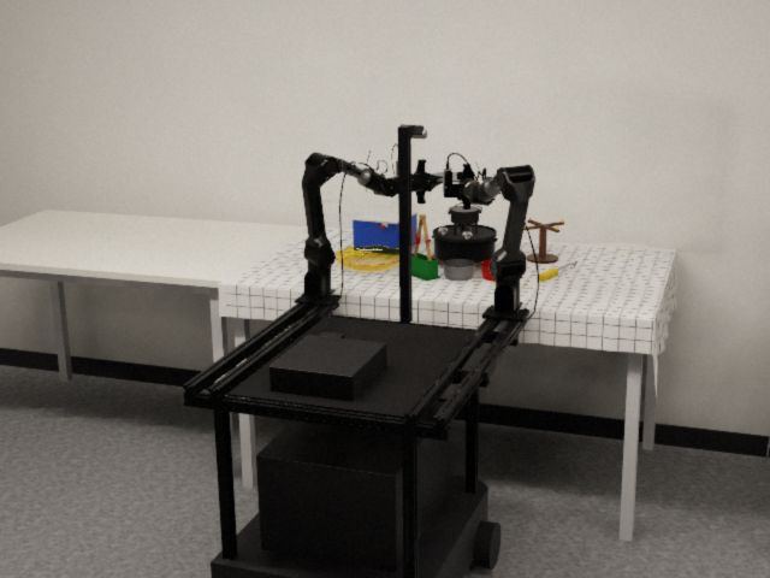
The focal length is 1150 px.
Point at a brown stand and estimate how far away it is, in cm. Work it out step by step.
Position in the image: (552, 258)
Endpoints: (542, 263), (543, 224)
Apparent span = √((543 - 542)² + (263 - 224)²) = 39 px
Physical span ≈ 13.6 cm
Depth = focal length × physical span / apparent span = 1150 × 13.6 / 39 = 401.0 cm
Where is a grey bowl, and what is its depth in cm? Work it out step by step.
Position in the image: (461, 271)
Endpoints: (444, 269), (473, 269)
Apparent span = 473 - 444 = 29 px
Physical span ≈ 9.7 cm
Depth = focal length × physical span / apparent span = 1150 × 9.7 / 29 = 384.7 cm
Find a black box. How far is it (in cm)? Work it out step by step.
Position in the image: (339, 372)
Endpoints: (274, 362), (380, 373)
Apparent span = √((380 - 274)² + (373 - 362)²) = 107 px
Physical span ≈ 28.4 cm
Depth = focal length × physical span / apparent span = 1150 × 28.4 / 107 = 305.2 cm
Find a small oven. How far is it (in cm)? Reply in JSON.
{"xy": [468, 218], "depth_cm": 390.5}
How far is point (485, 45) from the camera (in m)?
4.107
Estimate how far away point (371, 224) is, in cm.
409.5
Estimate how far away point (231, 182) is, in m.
4.591
